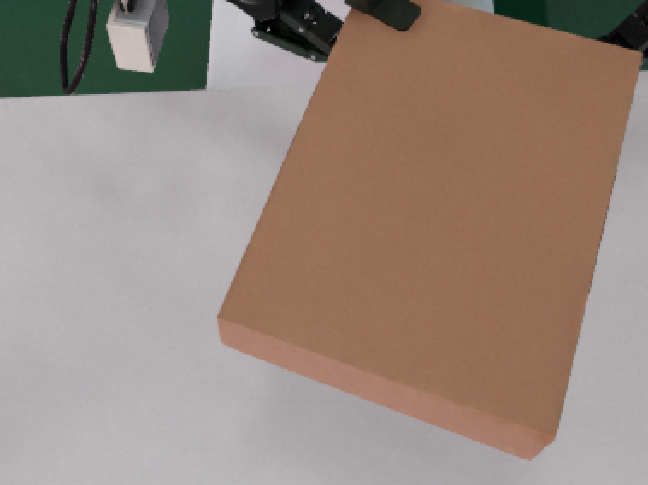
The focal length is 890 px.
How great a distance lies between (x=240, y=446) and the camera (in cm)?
66.5

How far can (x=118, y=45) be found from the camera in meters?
0.554

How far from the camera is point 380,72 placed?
0.523 meters

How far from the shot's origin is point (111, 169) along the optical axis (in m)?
0.767

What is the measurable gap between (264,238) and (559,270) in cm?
15.5

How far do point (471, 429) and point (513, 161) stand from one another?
14.7 cm

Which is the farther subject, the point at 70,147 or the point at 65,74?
the point at 70,147

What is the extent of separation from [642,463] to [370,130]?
34.1 cm

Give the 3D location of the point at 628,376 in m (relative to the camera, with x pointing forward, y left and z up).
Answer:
(0.701, -0.227, -0.100)

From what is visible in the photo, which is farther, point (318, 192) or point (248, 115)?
point (248, 115)

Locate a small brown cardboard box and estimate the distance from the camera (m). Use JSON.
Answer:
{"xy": [419, 171], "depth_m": 0.496}

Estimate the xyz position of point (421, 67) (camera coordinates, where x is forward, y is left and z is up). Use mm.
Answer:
(526, -58, 104)

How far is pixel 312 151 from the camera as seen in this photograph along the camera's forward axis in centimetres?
49.9

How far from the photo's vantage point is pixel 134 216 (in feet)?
2.452

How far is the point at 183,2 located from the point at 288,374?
4.049ft

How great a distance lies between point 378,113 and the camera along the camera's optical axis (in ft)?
1.677

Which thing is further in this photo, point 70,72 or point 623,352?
point 70,72

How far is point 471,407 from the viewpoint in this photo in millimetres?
443
